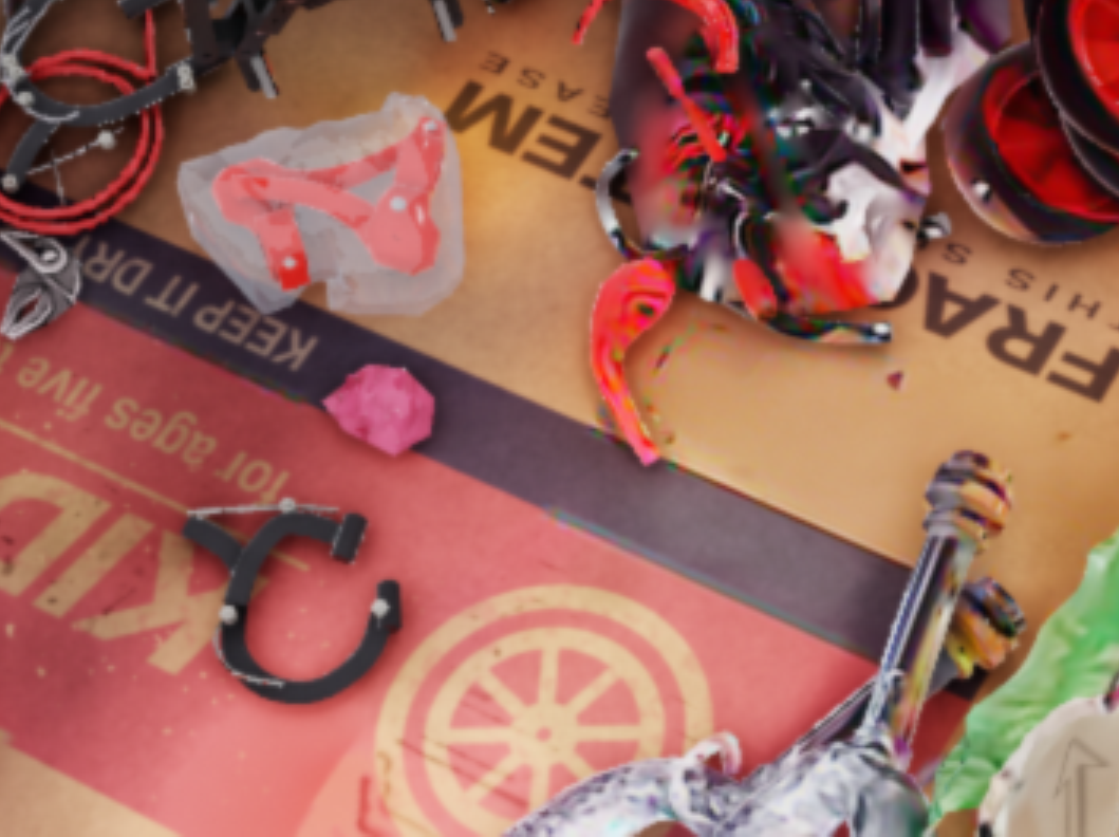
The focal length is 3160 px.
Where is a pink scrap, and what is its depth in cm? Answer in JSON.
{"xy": [372, 404], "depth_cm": 168.4}
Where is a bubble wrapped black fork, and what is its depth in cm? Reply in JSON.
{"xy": [876, 800], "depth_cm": 150.3}
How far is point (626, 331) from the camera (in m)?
1.688
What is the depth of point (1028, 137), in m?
1.717
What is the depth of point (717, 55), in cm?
171.9
